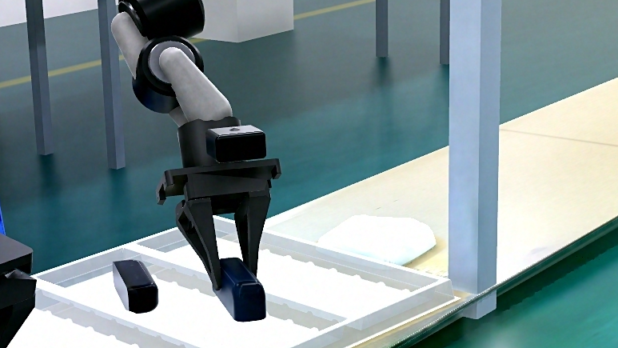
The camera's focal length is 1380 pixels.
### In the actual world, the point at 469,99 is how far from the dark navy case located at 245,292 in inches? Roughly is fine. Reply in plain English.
The point at 469,99 and the dark navy case located at 245,292 are 11 inches apart.

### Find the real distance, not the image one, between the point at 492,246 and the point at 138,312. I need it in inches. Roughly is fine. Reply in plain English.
The point at 138,312 lies at a distance from the point at 492,246 of about 13 inches.

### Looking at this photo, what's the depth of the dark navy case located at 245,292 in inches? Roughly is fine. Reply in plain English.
The distance between the lens and the dark navy case located at 245,292 is 45 inches.

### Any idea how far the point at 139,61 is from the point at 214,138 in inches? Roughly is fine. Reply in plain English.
The distance of the point at 139,61 from the point at 214,138 is about 5 inches.

